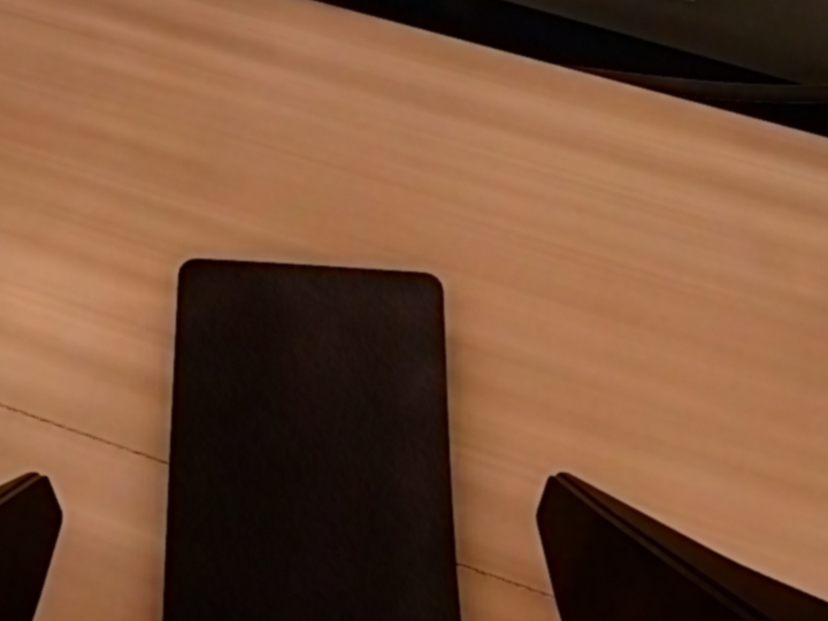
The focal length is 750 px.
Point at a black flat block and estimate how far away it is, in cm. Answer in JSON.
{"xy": [268, 567], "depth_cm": 13.6}
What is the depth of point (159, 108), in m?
0.211
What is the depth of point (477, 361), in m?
0.182
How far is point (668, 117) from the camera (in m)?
0.213
